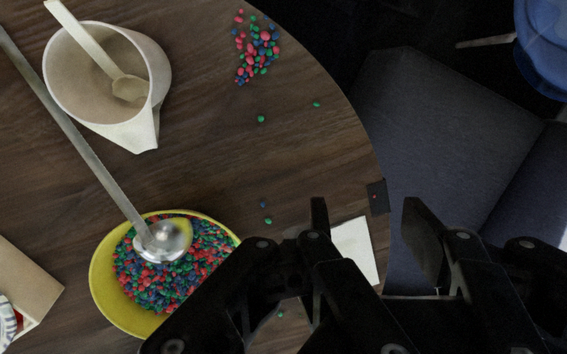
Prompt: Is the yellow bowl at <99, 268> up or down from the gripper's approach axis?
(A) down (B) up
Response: A

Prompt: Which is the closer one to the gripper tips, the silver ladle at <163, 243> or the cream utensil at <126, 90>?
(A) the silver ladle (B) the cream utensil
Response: A

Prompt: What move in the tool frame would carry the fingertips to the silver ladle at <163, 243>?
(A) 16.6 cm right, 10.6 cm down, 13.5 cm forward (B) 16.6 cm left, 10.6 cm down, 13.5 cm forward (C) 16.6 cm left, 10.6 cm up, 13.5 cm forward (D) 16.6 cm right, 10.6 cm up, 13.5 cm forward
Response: B

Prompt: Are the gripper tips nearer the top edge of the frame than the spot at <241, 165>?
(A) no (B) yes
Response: A

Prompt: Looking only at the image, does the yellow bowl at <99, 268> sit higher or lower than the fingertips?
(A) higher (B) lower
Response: B

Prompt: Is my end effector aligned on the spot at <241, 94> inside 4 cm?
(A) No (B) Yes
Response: A

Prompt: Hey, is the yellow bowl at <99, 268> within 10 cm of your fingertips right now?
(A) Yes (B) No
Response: B

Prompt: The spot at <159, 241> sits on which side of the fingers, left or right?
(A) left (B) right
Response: A

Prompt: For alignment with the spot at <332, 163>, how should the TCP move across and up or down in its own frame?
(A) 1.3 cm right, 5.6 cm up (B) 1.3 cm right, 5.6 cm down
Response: B

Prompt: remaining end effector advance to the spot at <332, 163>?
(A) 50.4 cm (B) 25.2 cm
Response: B

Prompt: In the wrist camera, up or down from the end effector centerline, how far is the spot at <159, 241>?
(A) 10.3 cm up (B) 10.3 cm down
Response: B

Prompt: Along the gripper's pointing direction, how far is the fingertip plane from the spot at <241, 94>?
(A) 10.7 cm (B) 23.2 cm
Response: B

